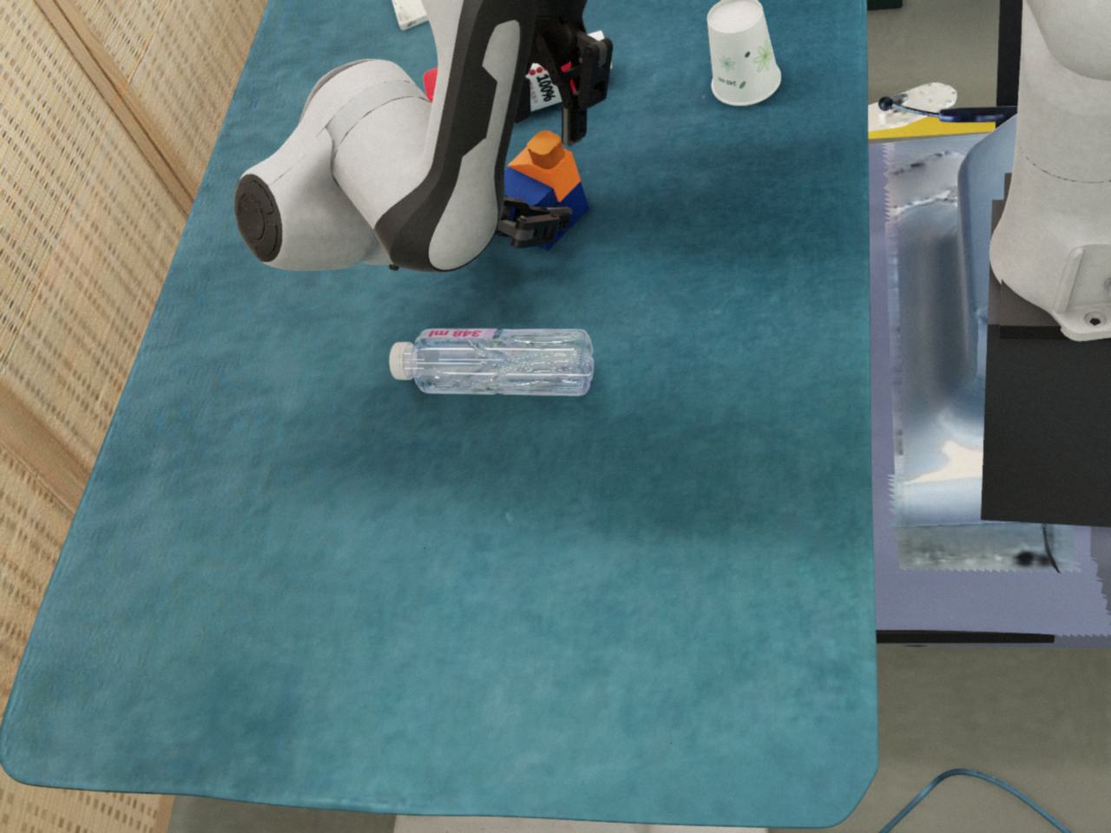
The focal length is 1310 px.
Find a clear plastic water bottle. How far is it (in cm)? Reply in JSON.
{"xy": [456, 351], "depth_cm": 114.7}
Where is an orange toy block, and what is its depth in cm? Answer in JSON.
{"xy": [545, 155], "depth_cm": 120.4}
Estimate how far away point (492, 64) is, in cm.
88.0
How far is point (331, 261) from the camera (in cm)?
105.1
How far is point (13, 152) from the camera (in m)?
1.59
